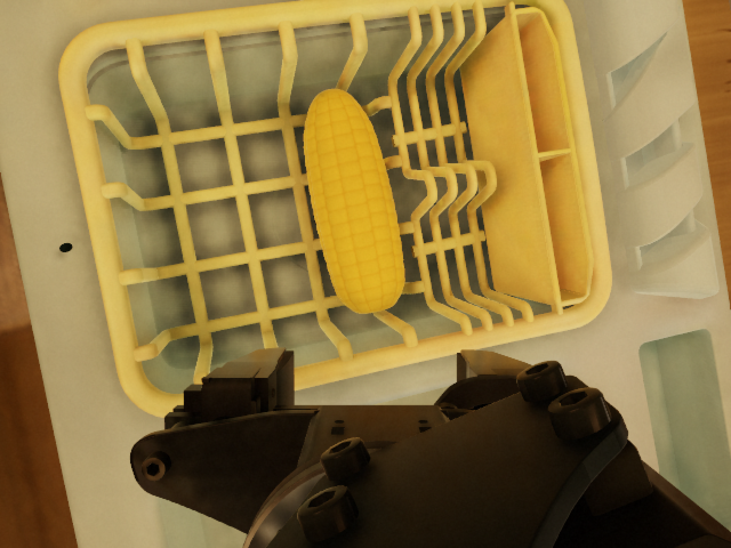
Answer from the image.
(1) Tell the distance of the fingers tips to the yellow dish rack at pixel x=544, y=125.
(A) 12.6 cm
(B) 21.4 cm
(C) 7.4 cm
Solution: (A) 12.6 cm
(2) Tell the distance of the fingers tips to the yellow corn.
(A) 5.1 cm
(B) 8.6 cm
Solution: (B) 8.6 cm
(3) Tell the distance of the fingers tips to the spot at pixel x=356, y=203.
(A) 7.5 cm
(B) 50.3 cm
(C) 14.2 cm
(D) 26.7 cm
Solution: (A) 7.5 cm
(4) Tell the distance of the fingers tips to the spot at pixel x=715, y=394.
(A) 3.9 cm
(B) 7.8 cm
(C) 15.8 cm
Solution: (C) 15.8 cm
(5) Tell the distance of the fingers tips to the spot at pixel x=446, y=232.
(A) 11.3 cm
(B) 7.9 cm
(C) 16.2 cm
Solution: (A) 11.3 cm
